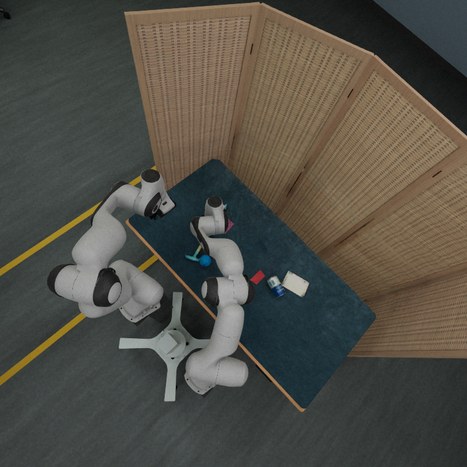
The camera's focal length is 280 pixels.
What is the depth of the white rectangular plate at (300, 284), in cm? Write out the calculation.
True span ~ 15.2 cm
Edges: (284, 277), (306, 290)
Span in the image = sqrt((306 - 284)**2 + (290 - 277)**2) = 26 px
Depth = focal length * true span / span in the image = 280 * 15.2 / 26 = 163.7 cm
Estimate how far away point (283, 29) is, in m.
1.103
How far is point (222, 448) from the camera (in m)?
2.001
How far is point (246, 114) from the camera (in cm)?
154.6
